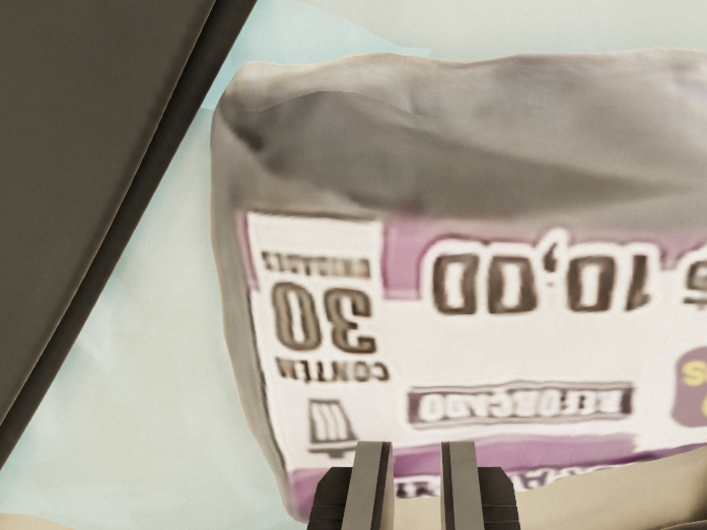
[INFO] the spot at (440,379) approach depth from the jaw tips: 0.04 m
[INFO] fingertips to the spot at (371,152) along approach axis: 0.05 m
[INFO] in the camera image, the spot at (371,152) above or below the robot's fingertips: above
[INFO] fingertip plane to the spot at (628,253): 0.03 m
